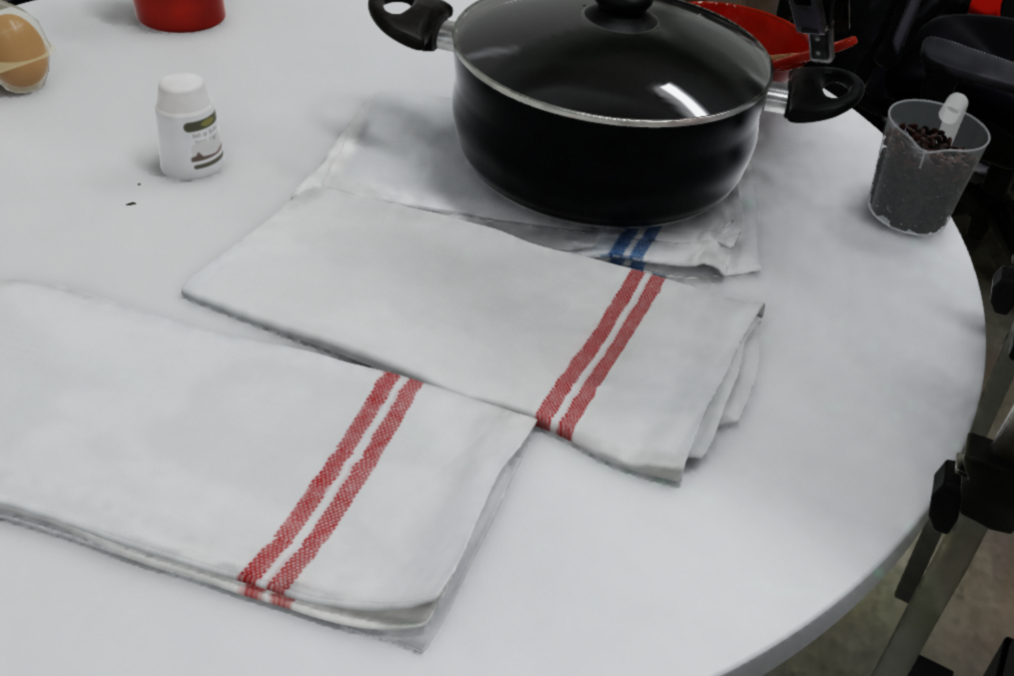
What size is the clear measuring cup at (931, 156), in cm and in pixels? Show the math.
Real size ≈ 11.3 cm
Edges: (914, 235), (944, 103)
Apparent size = √((944 − 914)² + (235 − 103)²) = 135 px
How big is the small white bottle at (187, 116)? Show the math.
Real size ≈ 7.7 cm
Edges: (183, 72), (194, 179)
Apparent size = √((194 − 183)² + (179 − 72)²) = 108 px
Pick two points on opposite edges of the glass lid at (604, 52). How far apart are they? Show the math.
Real size ≈ 24.0 cm
Edges: (456, 52), (767, 52)
Apparent size = 767 − 456 = 311 px
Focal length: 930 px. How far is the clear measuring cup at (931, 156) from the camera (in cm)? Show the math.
Distance = focal length × real size ÷ apparent size = 930 × 11.3 ÷ 135 = 77.8 cm
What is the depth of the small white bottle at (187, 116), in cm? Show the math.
Distance = focal length × real size ÷ apparent size = 930 × 7.7 ÷ 108 = 66.3 cm
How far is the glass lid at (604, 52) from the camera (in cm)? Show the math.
Distance = focal length × real size ÷ apparent size = 930 × 24.0 ÷ 311 = 71.8 cm
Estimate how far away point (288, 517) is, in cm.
45.3
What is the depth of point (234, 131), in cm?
74.4
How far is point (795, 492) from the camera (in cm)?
51.8
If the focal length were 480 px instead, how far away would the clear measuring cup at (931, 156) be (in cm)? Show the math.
Distance = focal length × real size ÷ apparent size = 480 × 11.3 ÷ 135 = 40.2 cm
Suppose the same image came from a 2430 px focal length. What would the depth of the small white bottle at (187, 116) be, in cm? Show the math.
Distance = focal length × real size ÷ apparent size = 2430 × 7.7 ÷ 108 = 173.2 cm
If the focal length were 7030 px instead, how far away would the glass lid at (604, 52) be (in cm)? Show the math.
Distance = focal length × real size ÷ apparent size = 7030 × 24.0 ÷ 311 = 542.5 cm
